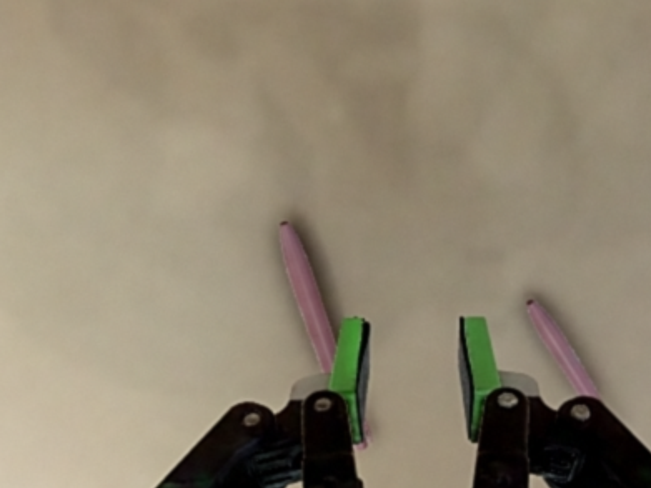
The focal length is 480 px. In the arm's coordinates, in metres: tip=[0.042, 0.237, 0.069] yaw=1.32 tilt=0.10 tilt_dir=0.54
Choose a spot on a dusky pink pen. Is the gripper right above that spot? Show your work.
Dusky pink pen: at (297, 265)
Going straight down, the gripper lands at: (405, 266)
Gap right in the image ≈ -0.045 m
Gap up in the image ≈ 0.009 m
Image right, in the arm's axes = (cos(yaw), sin(yaw)) = (cos(1.32), sin(1.32)) = (0.248, 0.969)
Image up, in the arm's axes = (-sin(yaw), cos(yaw)) = (-0.969, 0.248)
Move = gap right × image right + gap up × image up = -0.045 × (0.248, 0.969) + 0.009 × (-0.969, 0.248) = (-0.020, -0.041) m
New position = tip + move = (0.042, 0.237) + (-0.020, -0.041) = (0.022, 0.196) m
Length of the move = √((-0.020)² + (-0.041)²) = 0.046 m
Lined up (within 0.02 m)? 0.046 ≥ 0.02, so no
